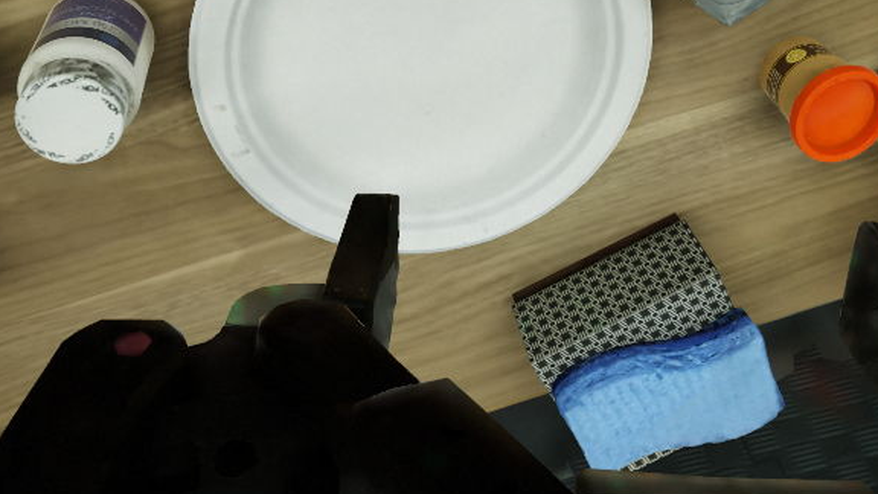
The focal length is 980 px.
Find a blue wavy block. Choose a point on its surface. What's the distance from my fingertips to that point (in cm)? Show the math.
Where the fingertips would meet: at (614, 233), depth: about 17.1 cm
Blue wavy block: at (656, 410), depth: about 51.3 cm
Forward = object depth - fingertip depth = 51.3 - 17.1 = 34.2 cm
Right of the fingertips: about 6.8 cm
Down from the fingertips: about 13.5 cm
Straight-line distance = sqrt(forward^2 + right^2 + down^2) = sqrt(34.2^2 + 6.8^2 + 13.5^2) = 37.4 cm
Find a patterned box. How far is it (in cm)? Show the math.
Position in the image: (679, 299)
Edges: (527, 356), (713, 263)
Size in the image = sqrt((713 - 527)^2 + (356 - 263)^2) = 208 px
Actual size: about 10.9 cm
Depth = focal length * actual size / size in the image = 980 * 10.9 / 208 = 51.4 cm
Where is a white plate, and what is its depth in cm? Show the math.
Position in the image: (485, 3)
Edges: (189, 41), (652, 41)
Size in the image = 652 - 189 = 463 px
Actual size: about 21.6 cm
Depth = focal length * actual size / size in the image = 980 * 21.6 / 463 = 45.7 cm
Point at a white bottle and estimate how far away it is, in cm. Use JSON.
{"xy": [72, 34], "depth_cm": 38.8}
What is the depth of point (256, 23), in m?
0.453
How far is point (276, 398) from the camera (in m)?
0.110
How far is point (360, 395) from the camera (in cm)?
10.1
